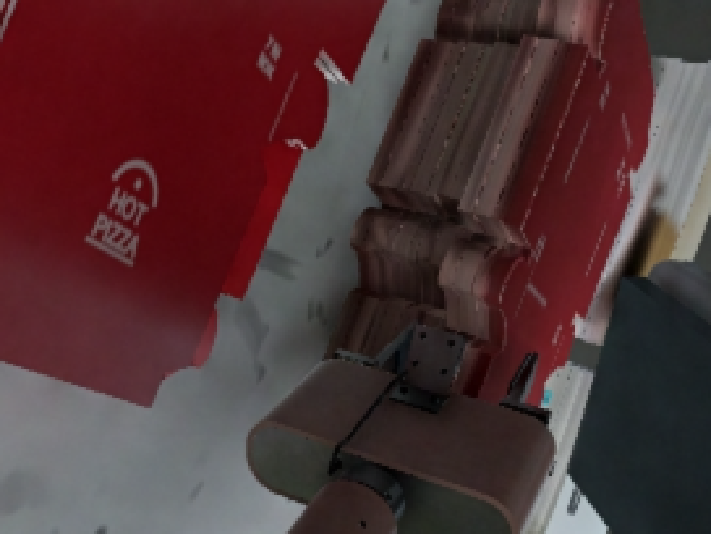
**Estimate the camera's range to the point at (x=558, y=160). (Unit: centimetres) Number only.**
58.5

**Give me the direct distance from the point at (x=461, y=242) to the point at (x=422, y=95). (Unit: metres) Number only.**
0.138

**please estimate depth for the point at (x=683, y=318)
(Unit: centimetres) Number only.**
7.6

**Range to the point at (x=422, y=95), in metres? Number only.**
0.672

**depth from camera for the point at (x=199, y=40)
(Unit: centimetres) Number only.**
36.7

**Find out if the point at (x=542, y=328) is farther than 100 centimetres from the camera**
nope

